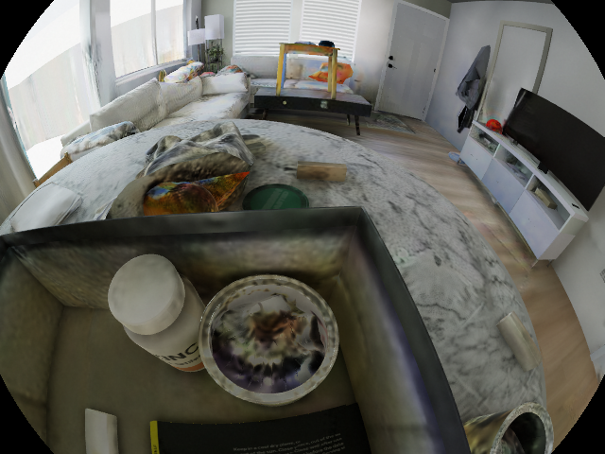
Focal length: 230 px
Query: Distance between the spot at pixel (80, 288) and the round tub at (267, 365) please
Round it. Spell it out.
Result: Nineteen centimetres.
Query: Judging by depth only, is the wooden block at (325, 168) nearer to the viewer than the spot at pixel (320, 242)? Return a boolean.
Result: False
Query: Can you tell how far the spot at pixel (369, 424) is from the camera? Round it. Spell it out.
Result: Twelve centimetres.
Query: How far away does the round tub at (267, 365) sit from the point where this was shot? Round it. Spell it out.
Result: Thirteen centimetres.
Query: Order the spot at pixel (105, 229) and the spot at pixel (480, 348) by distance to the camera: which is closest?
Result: The spot at pixel (105, 229).
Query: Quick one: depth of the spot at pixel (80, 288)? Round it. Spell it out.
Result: Fourteen centimetres.
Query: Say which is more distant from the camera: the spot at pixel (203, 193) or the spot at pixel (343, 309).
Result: The spot at pixel (203, 193).
